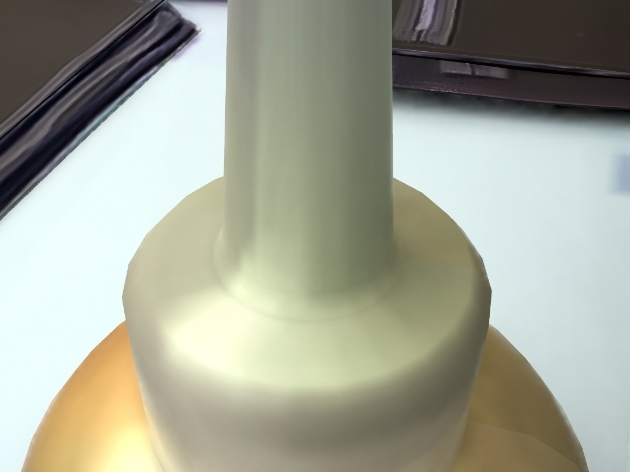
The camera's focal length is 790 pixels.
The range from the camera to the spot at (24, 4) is 36.8 cm.
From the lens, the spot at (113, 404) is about 7.9 cm away.
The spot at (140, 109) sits 32.1 cm from the camera.
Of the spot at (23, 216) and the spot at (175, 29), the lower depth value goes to the spot at (23, 216).
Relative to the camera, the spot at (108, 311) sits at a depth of 23.6 cm.
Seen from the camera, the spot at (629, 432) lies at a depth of 20.5 cm.
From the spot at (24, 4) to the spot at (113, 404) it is 33.5 cm.
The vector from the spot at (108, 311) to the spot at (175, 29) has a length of 17.3 cm.
